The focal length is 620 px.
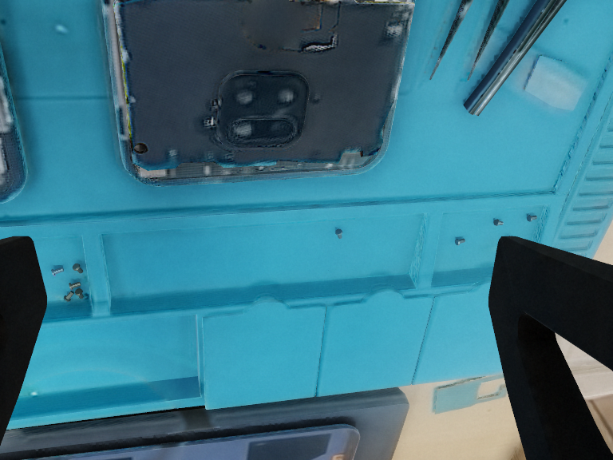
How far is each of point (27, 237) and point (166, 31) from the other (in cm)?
6.0

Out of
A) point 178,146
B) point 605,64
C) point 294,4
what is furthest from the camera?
point 605,64

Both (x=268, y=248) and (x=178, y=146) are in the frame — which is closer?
(x=178, y=146)

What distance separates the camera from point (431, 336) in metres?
0.235

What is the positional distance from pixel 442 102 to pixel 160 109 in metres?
0.082

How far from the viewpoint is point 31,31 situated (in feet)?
0.475

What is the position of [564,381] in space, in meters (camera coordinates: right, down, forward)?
(0.038, 0.022, 0.091)

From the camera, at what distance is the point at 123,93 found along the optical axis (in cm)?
15.1

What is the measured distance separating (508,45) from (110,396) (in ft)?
0.584

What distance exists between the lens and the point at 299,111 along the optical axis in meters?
0.159

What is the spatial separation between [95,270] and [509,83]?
136 mm

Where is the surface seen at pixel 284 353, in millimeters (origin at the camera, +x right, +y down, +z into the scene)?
(-8, 45, 223)

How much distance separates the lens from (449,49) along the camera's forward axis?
17.1cm

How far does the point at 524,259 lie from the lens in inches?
3.61

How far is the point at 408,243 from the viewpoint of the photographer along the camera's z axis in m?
0.216

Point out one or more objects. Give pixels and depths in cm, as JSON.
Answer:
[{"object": "thin rod", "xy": [492, 86], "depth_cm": 17.4}, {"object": "small white block", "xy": [563, 91], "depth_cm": 18.6}, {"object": "tweezers", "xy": [456, 24], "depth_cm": 16.2}]

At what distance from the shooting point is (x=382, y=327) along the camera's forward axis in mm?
226

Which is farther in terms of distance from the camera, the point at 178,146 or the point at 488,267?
the point at 488,267
